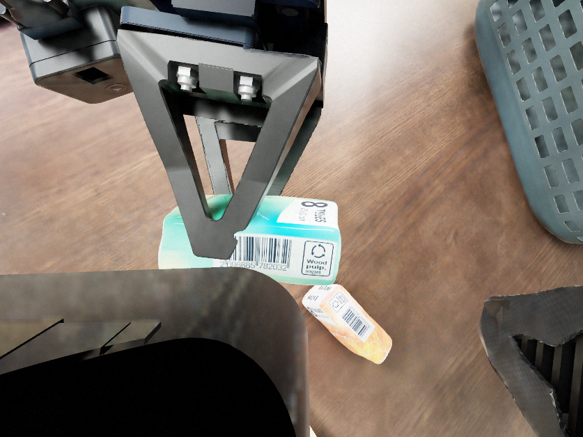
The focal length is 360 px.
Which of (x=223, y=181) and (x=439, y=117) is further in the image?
(x=439, y=117)

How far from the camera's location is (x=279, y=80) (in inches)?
4.52

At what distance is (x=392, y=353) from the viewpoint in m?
0.354

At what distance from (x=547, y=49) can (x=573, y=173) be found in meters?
0.183

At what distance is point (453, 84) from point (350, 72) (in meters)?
0.152

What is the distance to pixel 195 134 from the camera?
328 millimetres

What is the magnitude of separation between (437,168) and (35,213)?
0.396 meters

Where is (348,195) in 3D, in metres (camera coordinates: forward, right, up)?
(0.370, 0.060, 0.024)

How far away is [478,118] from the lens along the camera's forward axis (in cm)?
45.6

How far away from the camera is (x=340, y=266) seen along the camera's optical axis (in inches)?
13.87

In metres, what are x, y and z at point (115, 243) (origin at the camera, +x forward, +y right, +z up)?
(0.291, -0.140, -0.019)

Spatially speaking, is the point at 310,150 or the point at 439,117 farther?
the point at 439,117

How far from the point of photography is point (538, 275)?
0.439m

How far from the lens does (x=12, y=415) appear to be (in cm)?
1.5

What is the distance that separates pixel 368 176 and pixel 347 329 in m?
0.169

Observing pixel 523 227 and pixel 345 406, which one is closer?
pixel 345 406

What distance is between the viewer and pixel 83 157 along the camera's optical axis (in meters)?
0.295

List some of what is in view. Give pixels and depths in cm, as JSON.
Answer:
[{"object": "orange tissue packet", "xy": [344, 327], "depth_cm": 28.8}, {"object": "grey plastic basket", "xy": [579, 202], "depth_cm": 45.0}]
